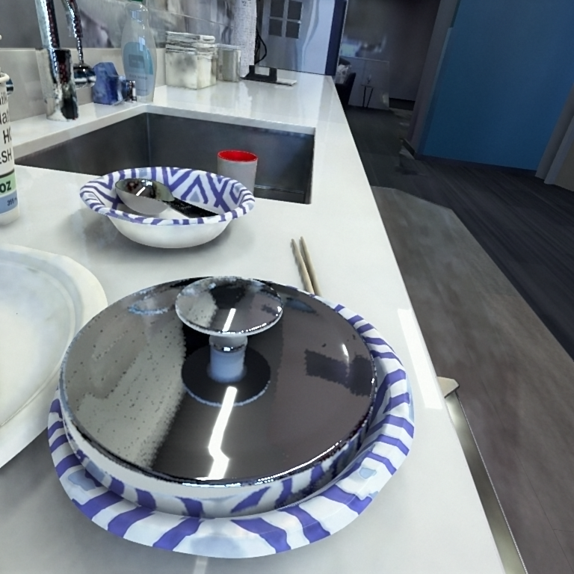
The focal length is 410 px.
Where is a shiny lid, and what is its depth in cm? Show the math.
Position in the image: (217, 356)
Edges: (59, 396), (375, 396)
Apparent size = 375 − 59 = 316 px
Real size ≈ 11.4 cm
Distance = focal length × real size ÷ apparent size = 410 × 11.4 ÷ 316 = 14.8 cm
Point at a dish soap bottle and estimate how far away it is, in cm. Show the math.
Position in the image: (132, 48)
Edges: (121, 51), (156, 51)
Apparent size = 156 − 121 = 35 px
Real size ≈ 8.1 cm
Distance = focal length × real size ÷ apparent size = 410 × 8.1 ÷ 35 = 94.9 cm
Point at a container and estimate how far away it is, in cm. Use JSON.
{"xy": [180, 69], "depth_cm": 131.0}
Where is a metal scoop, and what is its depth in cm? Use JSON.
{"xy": [128, 189], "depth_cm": 39.7}
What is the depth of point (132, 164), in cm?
96.1
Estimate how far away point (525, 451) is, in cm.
129.7
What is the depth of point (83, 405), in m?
0.138
